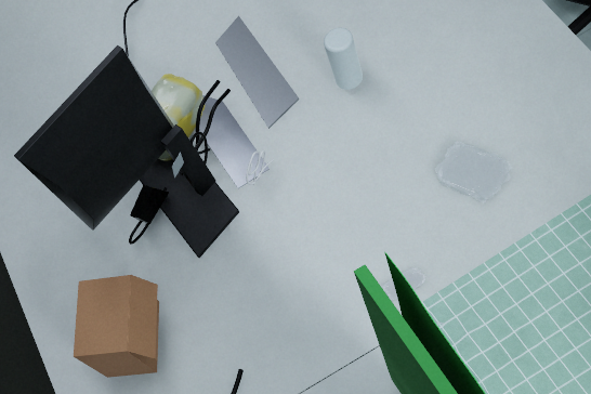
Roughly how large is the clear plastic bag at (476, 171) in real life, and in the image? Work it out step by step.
True size ≈ 14.1 cm
Opposite edges: (444, 158), (503, 183)
Size in the image = sqrt((503 - 444)^2 + (183 - 158)^2) = 64 px
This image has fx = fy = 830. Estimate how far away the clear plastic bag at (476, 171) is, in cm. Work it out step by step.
Depth = focal length * true size / size in the image = 830 * 14.1 / 64 = 182.9 cm
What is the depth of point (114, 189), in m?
1.75
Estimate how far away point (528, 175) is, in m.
1.81
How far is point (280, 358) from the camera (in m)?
1.79
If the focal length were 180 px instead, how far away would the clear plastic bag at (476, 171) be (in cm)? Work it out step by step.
Depth = focal length * true size / size in the image = 180 * 14.1 / 64 = 39.7 cm
